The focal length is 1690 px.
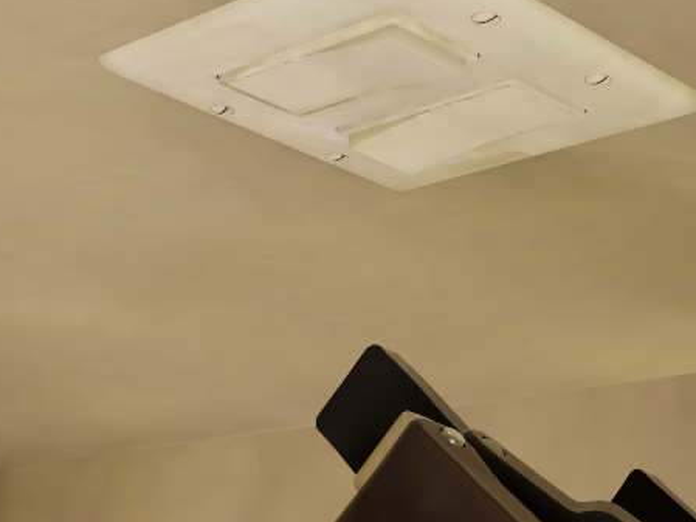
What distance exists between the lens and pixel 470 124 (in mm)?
472

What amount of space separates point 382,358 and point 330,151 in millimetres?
178

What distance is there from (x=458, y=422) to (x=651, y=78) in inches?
6.30

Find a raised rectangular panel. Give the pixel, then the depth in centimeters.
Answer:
[368,59], 43.0 centimeters

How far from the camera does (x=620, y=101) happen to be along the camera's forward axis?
0.46 metres

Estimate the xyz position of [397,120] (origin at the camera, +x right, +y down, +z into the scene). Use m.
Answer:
(0.014, -0.040, 0.473)

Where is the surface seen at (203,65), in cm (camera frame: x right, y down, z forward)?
(-3.8, -5.2, 45.0)

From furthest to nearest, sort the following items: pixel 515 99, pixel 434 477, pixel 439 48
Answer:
pixel 515 99 > pixel 439 48 > pixel 434 477

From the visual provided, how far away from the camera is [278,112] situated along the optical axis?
47.7cm

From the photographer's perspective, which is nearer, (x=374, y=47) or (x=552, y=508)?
(x=552, y=508)

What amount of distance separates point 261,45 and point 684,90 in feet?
0.38

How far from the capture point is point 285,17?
0.42 m

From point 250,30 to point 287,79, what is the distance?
2.7 cm

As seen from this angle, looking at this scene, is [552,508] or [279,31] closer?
[552,508]

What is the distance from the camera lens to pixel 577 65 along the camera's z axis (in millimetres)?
435

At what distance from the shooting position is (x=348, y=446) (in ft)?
1.09

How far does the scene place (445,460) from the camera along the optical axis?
277mm

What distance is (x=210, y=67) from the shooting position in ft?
1.48

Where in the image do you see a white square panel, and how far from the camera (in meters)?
(371, 0), 0.407 meters
